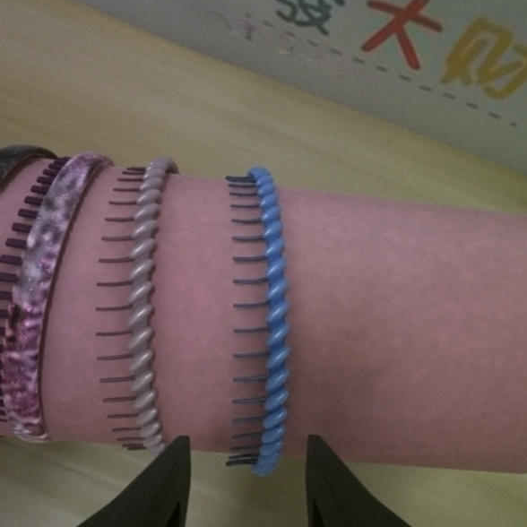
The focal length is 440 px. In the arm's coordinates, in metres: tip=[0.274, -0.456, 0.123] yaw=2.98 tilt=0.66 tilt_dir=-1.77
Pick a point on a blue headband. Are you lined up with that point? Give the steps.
Blue headband: pixel (276, 365)
Spot straight below the gripper: (247, 443)
Error right in the picture: about 0.008 m
Error up in the picture: about 0.025 m
Picture right, in the arm's axes = (cos(yaw), sin(yaw)) = (cos(2.98), sin(2.98)) = (-0.987, 0.161)
Picture up, in the arm's axes = (-sin(yaw), cos(yaw)) = (-0.161, -0.987)
Move = error right * picture right + error up * picture up = 0.008 * (-0.987, 0.161) + 0.025 * (-0.161, -0.987) = (-0.012, -0.023) m
Goal = tip + move = (0.274, -0.456) + (-0.012, -0.023) = (0.262, -0.479) m
Length of the move = sqrt((-0.012)^2 + (-0.023)^2) = 0.026 m
Lined up (within 0.02 m)? 0.026 >= 0.02, so no
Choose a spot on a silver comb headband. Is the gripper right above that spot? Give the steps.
Silver comb headband: pixel (144, 395)
Spot straight below the gripper: (247, 443)
Error right in the picture: about -0.033 m
Error up in the picture: about 0.016 m
Picture right, in the arm's axes = (cos(yaw), sin(yaw)) = (cos(2.98), sin(2.98)) = (-0.987, 0.161)
Picture up, in the arm's axes = (-sin(yaw), cos(yaw)) = (-0.161, -0.987)
Move = error right * picture right + error up * picture up = -0.033 * (-0.987, 0.161) + 0.016 * (-0.161, -0.987) = (0.030, -0.021) m
Goal = tip + move = (0.274, -0.456) + (0.030, -0.021) = (0.304, -0.477) m
Length of the move = sqrt(0.030^2 + (-0.021)^2) = 0.037 m
Lined up (within 0.02 m)? 0.037 >= 0.02, so no
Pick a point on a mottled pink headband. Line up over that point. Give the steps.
Mottled pink headband: pixel (61, 197)
Spot straight below the gripper: (247, 443)
Error right in the picture: about -0.063 m
Error up in the picture: about 0.077 m
Picture right, in the arm's axes = (cos(yaw), sin(yaw)) = (cos(2.98), sin(2.98)) = (-0.987, 0.161)
Picture up, in the arm's axes = (-sin(yaw), cos(yaw)) = (-0.161, -0.987)
Move = error right * picture right + error up * picture up = -0.063 * (-0.987, 0.161) + 0.077 * (-0.161, -0.987) = (0.050, -0.086) m
Goal = tip + move = (0.274, -0.456) + (0.050, -0.086) = (0.324, -0.542) m
Length of the move = sqrt(0.050^2 + (-0.086)^2) = 0.099 m
Lined up before the move (within 0.02 m)? 0.099 >= 0.02, so no
